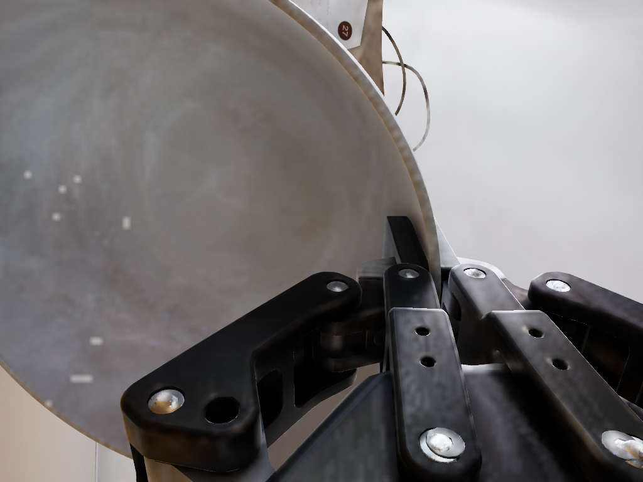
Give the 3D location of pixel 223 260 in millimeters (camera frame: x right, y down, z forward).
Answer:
(-44, 9, 225)

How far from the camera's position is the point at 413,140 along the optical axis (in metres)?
0.725

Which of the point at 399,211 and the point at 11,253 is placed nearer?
the point at 399,211

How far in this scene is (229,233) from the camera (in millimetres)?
218

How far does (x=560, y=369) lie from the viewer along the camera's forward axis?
0.291ft

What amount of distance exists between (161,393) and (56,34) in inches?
5.38

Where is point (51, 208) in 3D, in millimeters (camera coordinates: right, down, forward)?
(-113, -14, 208)

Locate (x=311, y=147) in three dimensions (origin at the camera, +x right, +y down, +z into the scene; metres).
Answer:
(-0.004, -0.036, 0.191)

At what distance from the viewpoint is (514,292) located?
127mm

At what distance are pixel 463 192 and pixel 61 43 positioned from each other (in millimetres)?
575

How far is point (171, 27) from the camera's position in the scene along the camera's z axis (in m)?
0.172

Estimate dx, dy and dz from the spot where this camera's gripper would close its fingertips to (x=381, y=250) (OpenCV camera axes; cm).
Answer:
(-0.7, 0.2, 1.7)

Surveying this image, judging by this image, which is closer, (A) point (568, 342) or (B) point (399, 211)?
(A) point (568, 342)

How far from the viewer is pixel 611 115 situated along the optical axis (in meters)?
0.839

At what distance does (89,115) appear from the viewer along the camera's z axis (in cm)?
19.8

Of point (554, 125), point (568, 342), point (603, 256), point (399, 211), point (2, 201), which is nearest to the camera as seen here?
point (568, 342)

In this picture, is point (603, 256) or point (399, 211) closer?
point (399, 211)

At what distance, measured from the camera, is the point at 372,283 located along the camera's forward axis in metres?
0.130

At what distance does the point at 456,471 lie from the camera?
0.067 m

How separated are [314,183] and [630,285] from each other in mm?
568

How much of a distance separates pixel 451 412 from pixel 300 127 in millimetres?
135

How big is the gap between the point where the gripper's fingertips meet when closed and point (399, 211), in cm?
1.2

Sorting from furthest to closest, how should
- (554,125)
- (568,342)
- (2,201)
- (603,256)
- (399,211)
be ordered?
1. (554,125)
2. (603,256)
3. (2,201)
4. (399,211)
5. (568,342)

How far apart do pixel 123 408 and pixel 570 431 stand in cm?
7.1

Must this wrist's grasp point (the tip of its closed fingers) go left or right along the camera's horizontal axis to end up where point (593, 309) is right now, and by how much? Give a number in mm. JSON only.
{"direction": "right", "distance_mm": 31}

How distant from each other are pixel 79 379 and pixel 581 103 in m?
0.892

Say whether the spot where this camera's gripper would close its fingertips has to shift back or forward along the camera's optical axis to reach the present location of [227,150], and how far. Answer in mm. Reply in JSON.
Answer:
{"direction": "forward", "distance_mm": 33}
